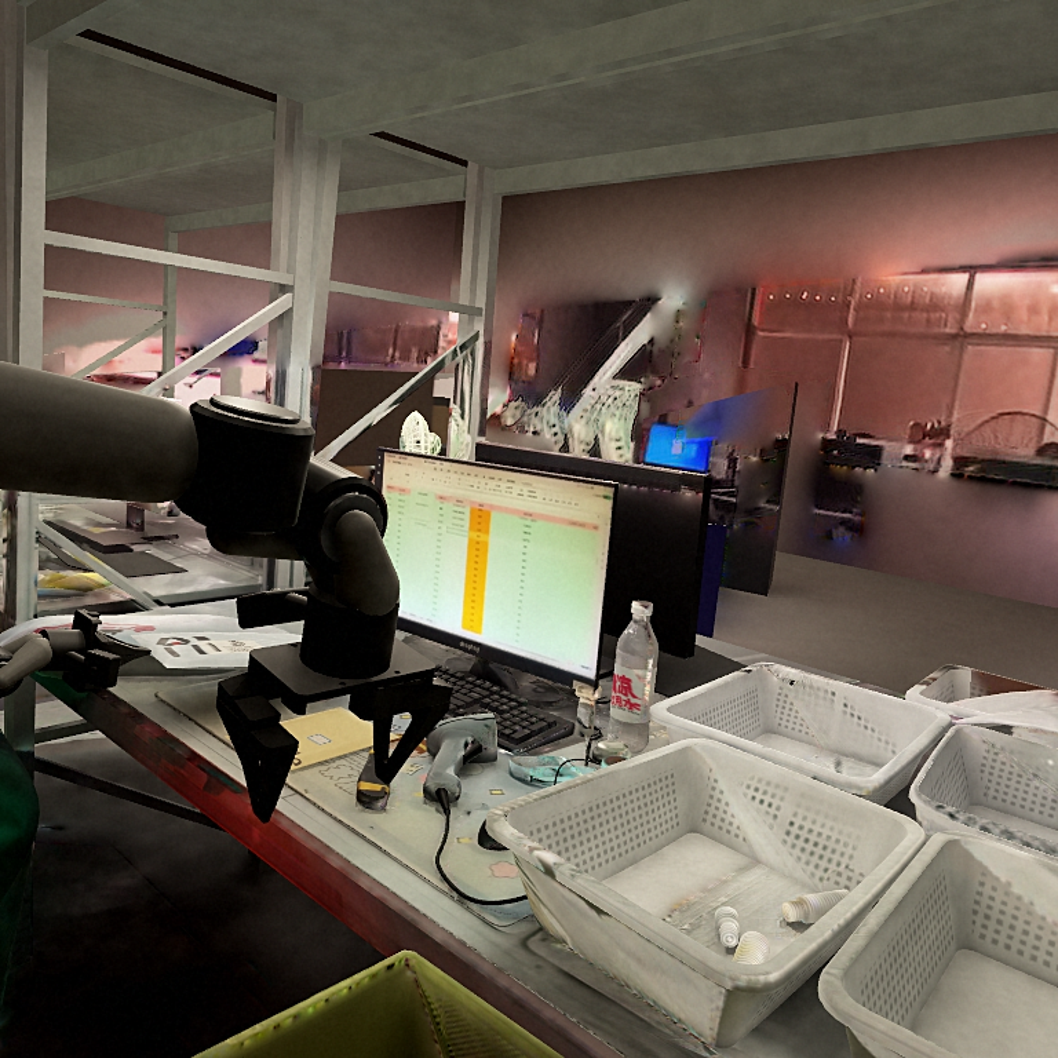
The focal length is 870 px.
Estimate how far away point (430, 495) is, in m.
1.54
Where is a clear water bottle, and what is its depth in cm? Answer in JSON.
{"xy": [645, 649], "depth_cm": 128.8}
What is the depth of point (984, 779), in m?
1.24
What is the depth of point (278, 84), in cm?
178.5
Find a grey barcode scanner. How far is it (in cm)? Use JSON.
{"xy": [453, 741], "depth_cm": 119.5}
